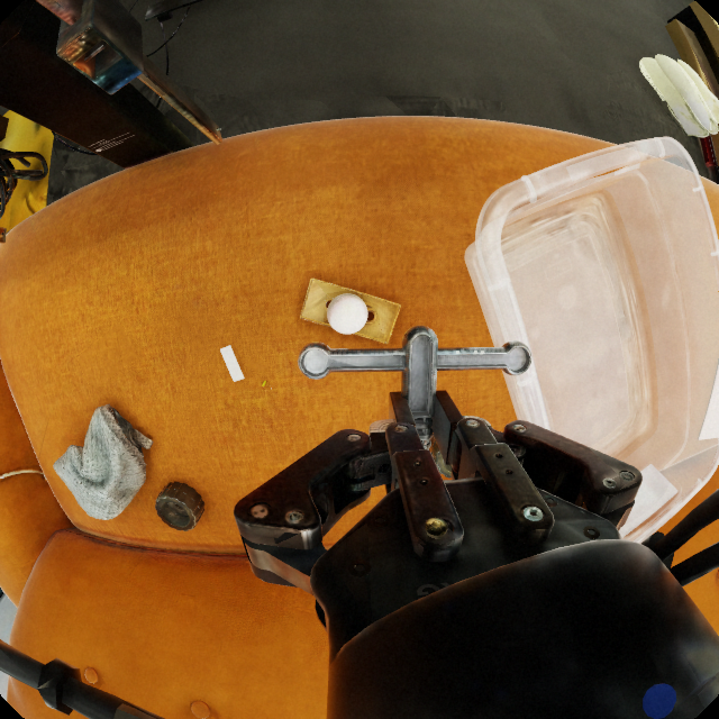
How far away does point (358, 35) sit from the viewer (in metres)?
0.62

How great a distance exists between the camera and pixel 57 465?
305mm

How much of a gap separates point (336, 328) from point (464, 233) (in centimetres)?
15.9

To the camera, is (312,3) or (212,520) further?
(312,3)

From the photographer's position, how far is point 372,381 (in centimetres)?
34.0

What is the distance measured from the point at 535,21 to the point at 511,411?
126.8cm

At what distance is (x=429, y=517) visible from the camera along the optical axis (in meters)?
0.07

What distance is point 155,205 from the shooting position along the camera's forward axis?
30.1cm

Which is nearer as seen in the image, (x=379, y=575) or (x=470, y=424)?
(x=379, y=575)

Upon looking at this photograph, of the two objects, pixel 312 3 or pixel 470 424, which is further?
pixel 312 3

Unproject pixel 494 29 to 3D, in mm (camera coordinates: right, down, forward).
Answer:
(411, -1002, 618)

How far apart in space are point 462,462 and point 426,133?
0.35 meters

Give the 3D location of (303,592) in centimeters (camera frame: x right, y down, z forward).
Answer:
(-6.4, 27.0, 32.5)

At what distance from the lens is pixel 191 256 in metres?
0.31

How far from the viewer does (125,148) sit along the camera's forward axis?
287mm

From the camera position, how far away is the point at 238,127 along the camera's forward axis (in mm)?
670

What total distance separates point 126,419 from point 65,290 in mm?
183
